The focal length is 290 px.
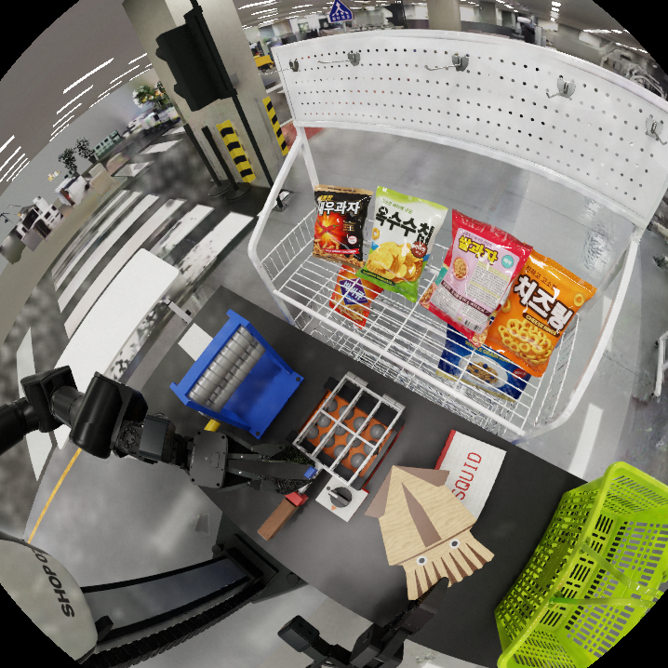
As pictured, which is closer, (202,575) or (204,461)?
(204,461)

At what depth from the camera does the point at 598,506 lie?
0.724 ft

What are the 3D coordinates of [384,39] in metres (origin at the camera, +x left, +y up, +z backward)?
(-0.074, 0.436, -0.263)

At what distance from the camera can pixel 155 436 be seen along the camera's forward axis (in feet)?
0.814

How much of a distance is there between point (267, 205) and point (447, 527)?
0.678 m

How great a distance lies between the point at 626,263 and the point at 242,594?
1336 mm

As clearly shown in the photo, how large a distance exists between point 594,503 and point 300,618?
1.476 ft

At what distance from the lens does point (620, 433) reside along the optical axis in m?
0.998

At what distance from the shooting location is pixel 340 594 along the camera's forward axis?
382 mm

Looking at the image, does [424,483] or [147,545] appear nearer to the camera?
[424,483]

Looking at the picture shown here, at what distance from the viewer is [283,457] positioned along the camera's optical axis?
380 millimetres

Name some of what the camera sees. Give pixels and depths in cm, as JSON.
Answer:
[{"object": "pink snack", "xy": [486, 270], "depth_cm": 48.4}, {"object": "roller", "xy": [244, 375], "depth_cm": 48.1}, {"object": "snack rack", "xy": [638, 217], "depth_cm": 21.7}, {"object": "orange snack bag", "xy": [541, 302], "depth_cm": 43.0}, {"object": "green shopping basket", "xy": [594, 508], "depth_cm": 22.4}, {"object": "squid", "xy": [437, 545], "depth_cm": 28.9}]

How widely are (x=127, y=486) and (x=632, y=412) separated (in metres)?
3.293

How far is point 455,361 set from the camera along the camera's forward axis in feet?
2.337

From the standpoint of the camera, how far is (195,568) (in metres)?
0.662

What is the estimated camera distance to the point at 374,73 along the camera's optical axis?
328mm

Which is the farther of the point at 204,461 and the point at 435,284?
the point at 435,284

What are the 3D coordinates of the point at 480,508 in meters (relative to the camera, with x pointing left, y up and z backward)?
(-0.259, -0.310, -0.402)
